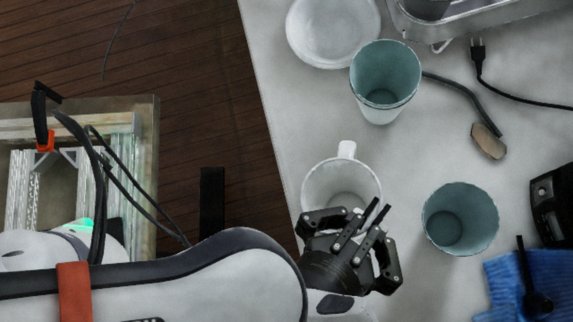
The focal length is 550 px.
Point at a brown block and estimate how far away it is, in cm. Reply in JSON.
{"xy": [488, 139], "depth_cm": 78.0}
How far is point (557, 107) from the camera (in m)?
0.761
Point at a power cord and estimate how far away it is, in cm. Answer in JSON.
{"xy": [479, 56], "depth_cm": 80.3}
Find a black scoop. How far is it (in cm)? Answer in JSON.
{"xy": [532, 302], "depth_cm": 71.3}
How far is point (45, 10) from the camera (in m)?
1.983
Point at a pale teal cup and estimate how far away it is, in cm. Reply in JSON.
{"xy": [376, 77], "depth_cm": 77.3}
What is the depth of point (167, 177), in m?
1.791
